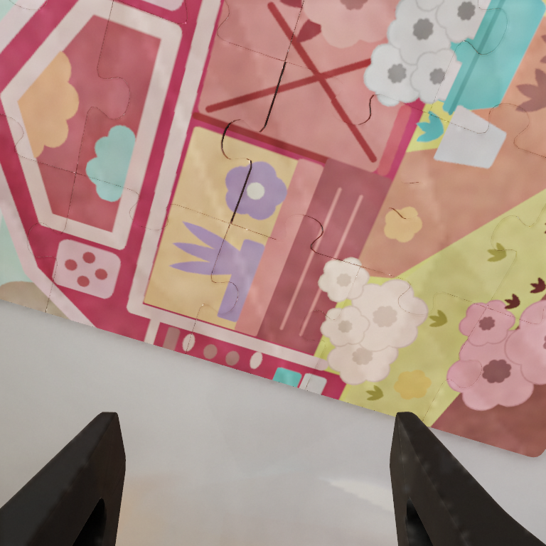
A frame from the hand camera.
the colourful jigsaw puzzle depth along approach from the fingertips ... 9.3 centimetres
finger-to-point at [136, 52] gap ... 11.5 centimetres
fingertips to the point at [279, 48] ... 10.9 centimetres
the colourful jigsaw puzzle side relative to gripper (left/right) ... Right
